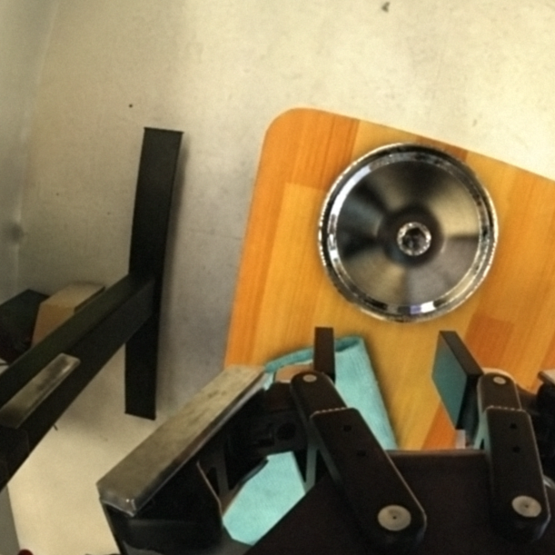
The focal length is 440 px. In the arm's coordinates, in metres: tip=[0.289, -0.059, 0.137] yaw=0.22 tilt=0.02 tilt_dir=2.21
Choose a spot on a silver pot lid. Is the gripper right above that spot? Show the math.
Silver pot lid: pixel (392, 241)
Going straight down, the gripper lands at: (365, 288)
Gap right in the image: about 0.012 m
Gap up in the image: about 0.028 m
Image right, in the arm's axes = (cos(yaw), sin(yaw)) = (cos(0.22), sin(0.22)) = (0.976, 0.218)
Image up, in the arm's axes = (-sin(yaw), cos(yaw)) = (-0.218, 0.976)
Move = gap right * image right + gap up * image up = 0.012 * (0.976, 0.218) + 0.028 * (-0.218, 0.976) = (0.006, 0.030) m
New position = tip + move = (0.289, -0.059) + (0.006, 0.030) = (0.295, -0.029) m
Distance to move = sqrt(0.006^2 + 0.030^2) = 0.031 m
Lined up (within 0.02 m)? 0.031 >= 0.02, so no
